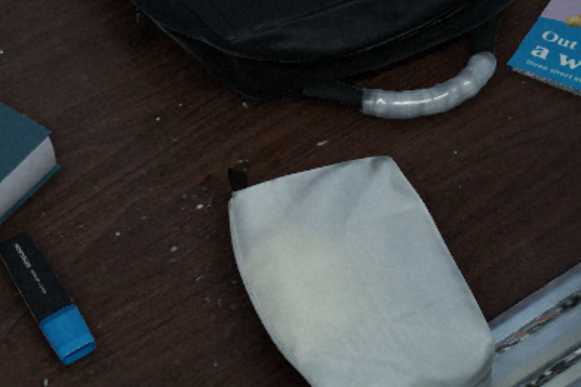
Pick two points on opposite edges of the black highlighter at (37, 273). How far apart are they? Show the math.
Actual span ≈ 2.6 cm
Endpoints: (16, 286), (50, 266)
Span in pixels = sqrt((50 - 16)^2 + (286 - 266)^2) = 39 px
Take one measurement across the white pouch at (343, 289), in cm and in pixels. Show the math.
Actual span ≈ 12.7 cm
Endpoints: (265, 329), (442, 240)
Span in pixels = sqrt((442 - 265)^2 + (329 - 240)^2) = 198 px
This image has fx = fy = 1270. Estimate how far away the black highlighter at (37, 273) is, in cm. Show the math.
Distance from the camera = focal length * actual span / span in pixels = 1270 * 2.6 / 39 = 84.7 cm
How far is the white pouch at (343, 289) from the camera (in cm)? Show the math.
Distance from the camera = focal length * actual span / span in pixels = 1270 * 12.7 / 198 = 81.5 cm
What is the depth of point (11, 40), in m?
1.039
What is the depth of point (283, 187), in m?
0.844
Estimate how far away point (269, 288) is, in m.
0.799
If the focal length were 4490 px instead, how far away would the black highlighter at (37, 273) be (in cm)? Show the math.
Distance from the camera = focal length * actual span / span in pixels = 4490 * 2.6 / 39 = 299.3 cm
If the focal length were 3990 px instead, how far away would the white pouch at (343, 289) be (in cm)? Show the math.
Distance from the camera = focal length * actual span / span in pixels = 3990 * 12.7 / 198 = 255.9 cm
